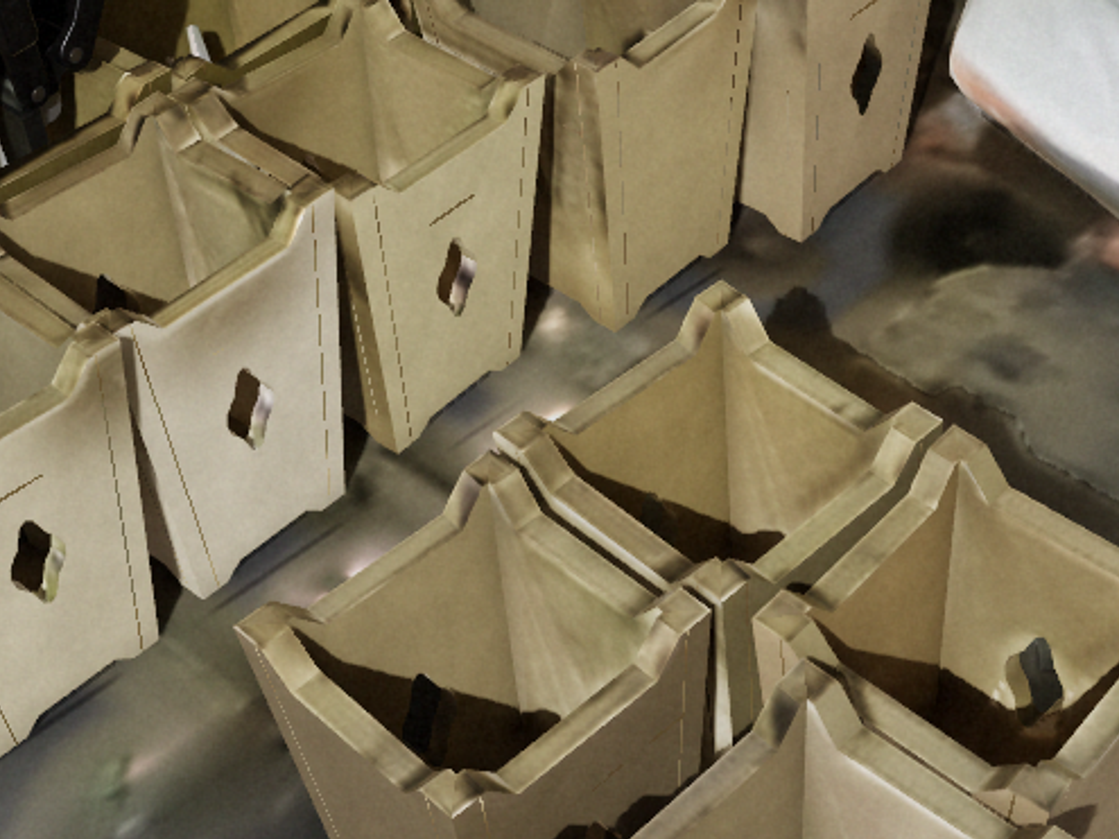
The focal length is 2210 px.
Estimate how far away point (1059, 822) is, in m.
0.56
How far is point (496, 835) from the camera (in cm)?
55.6
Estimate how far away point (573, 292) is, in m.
0.87
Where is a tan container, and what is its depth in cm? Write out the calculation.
Pixel: (374, 136)
Endpoints: (325, 30), (509, 363)
Apparent size = sqrt((509 - 325)**2 + (363 - 30)**2) = 380 px
Real size ~ 14.1 cm
Depth = focal length * real size / apparent size = 2210 * 14.1 / 380 = 82.0 cm
